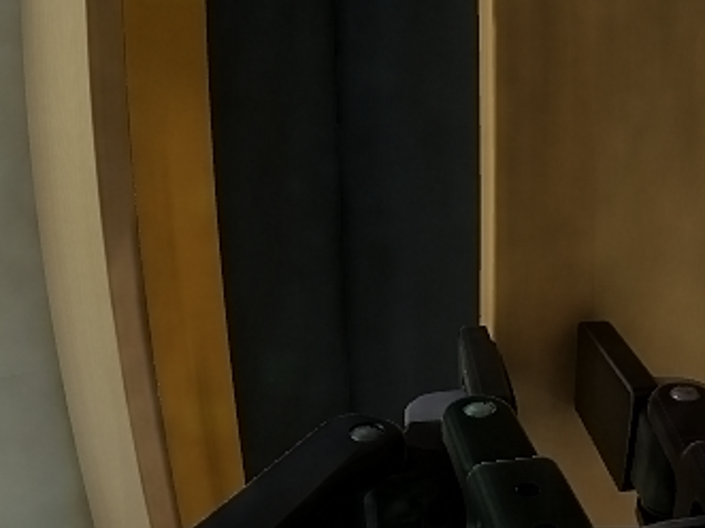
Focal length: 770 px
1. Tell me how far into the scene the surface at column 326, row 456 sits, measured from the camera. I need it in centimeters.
Approx. 11 cm.
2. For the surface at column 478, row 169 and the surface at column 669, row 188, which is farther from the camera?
The surface at column 478, row 169.
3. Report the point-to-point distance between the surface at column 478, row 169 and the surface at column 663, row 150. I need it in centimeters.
Approx. 26 cm.
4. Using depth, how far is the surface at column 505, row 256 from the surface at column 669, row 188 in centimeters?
Approx. 5 cm.
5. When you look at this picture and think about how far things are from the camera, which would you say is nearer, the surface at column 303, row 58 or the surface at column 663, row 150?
The surface at column 663, row 150.
